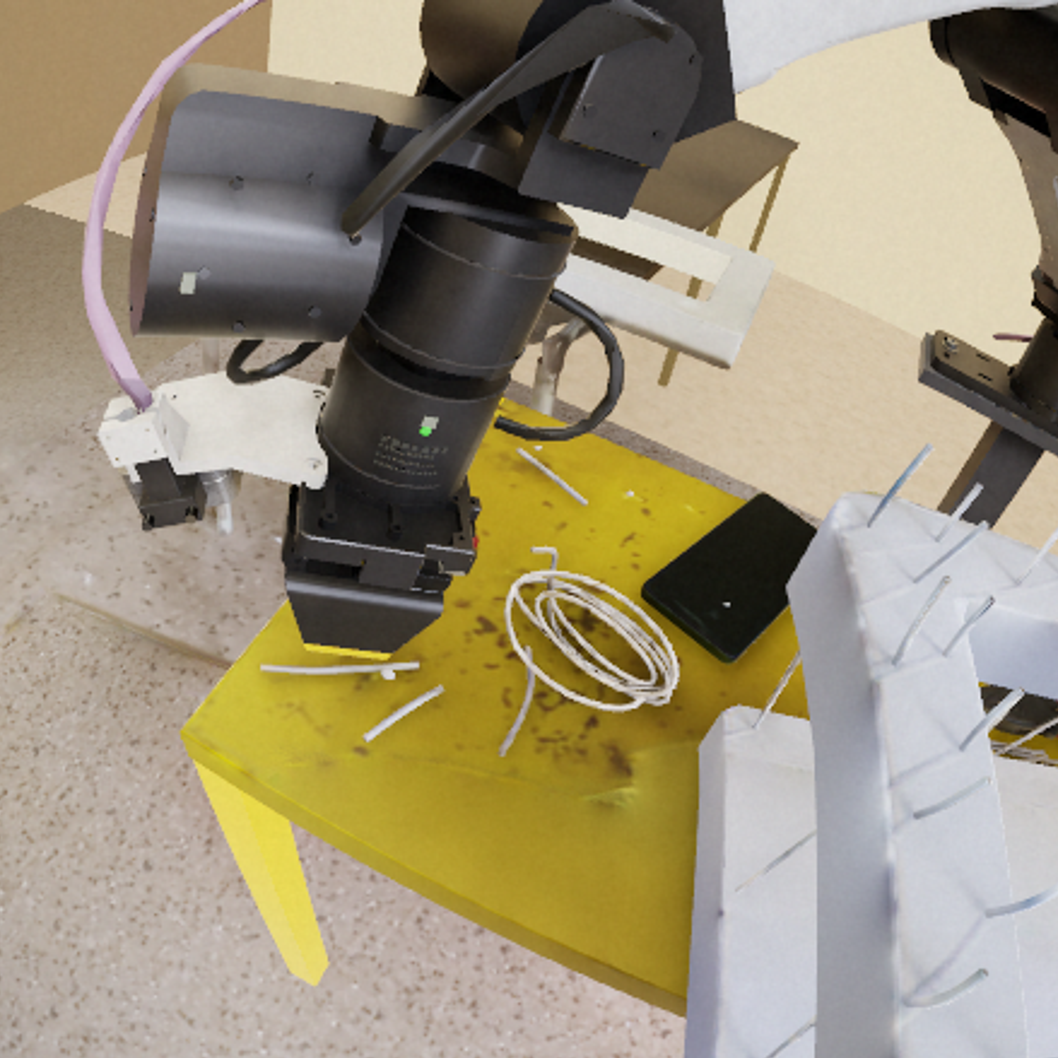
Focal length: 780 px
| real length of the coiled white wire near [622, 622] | 4.0in. |
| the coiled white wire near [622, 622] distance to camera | 15.7in. |
